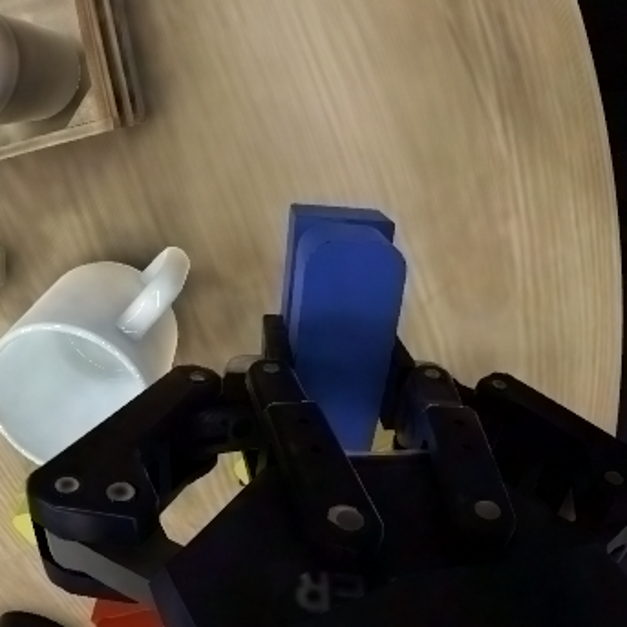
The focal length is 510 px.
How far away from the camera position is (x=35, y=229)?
246 mm

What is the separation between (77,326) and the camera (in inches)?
6.99

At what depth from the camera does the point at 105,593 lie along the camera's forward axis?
8.3 centimetres

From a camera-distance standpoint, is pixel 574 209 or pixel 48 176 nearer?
pixel 48 176

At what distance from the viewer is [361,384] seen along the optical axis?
0.149 meters

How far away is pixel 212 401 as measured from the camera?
119 millimetres

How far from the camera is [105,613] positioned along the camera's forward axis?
338mm

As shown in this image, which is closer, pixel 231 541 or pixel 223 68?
pixel 231 541

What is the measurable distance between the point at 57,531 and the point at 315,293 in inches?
3.42

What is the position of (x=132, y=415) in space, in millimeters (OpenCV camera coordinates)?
(-37, 22, 102)

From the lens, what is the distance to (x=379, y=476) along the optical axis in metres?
0.099

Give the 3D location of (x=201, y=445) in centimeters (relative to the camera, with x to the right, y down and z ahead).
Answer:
(-2.7, 3.3, 12.2)

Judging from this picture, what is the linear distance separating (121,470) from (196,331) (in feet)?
0.658

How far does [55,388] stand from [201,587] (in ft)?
0.688

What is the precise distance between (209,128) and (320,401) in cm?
15.7

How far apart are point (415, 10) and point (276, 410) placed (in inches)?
8.69

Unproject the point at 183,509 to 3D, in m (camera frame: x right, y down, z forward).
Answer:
(-0.087, 0.140, 0.337)

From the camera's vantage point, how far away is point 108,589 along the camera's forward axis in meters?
0.083

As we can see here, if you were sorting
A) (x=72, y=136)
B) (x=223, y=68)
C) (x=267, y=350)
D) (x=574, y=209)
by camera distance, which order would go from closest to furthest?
(x=267, y=350)
(x=72, y=136)
(x=223, y=68)
(x=574, y=209)

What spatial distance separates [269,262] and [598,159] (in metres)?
0.210

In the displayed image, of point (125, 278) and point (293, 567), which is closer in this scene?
point (293, 567)

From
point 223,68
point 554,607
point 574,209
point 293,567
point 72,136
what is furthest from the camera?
point 574,209

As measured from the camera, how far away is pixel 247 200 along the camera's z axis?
25.6 cm
